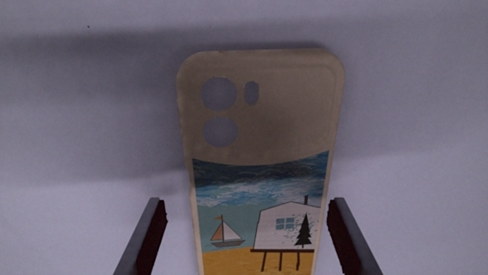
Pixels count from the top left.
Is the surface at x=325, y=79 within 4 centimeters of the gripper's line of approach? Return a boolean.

False

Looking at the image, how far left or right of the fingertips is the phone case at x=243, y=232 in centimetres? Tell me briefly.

For the phone case at x=243, y=232: 0.2 centimeters left.

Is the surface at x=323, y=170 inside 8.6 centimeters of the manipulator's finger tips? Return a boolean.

True

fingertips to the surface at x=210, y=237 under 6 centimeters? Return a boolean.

True

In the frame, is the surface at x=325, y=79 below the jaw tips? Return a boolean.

False.

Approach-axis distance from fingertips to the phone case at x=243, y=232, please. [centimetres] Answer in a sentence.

That'd be 1.0 centimeters.

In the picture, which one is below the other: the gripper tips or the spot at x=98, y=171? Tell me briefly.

In the picture, the gripper tips are below the spot at x=98, y=171.

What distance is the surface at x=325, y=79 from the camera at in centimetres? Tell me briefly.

14.0 centimeters or so.

